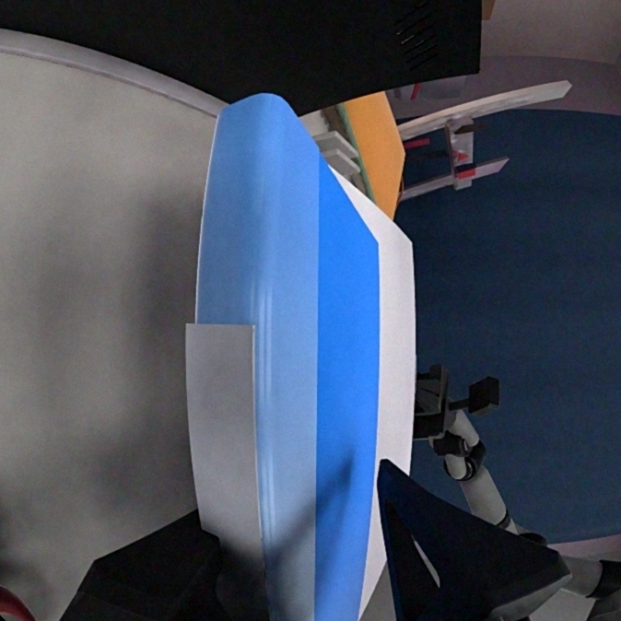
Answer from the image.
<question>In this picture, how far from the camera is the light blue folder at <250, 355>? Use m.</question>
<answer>0.05 m</answer>
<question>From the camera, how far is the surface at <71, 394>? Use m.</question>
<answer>0.08 m</answer>
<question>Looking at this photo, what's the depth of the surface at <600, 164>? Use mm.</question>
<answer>814 mm</answer>
